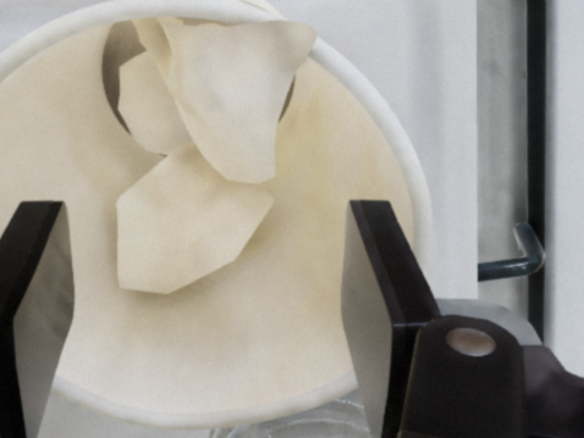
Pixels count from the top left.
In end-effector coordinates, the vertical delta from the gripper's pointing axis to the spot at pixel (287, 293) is 3.5 centimeters down.
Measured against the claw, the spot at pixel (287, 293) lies right.
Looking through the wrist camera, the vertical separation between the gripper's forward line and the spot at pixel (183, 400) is 4.3 centimeters down.
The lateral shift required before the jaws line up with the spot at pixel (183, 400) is 0.5 centimeters to the left.
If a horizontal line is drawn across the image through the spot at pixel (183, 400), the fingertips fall above it.
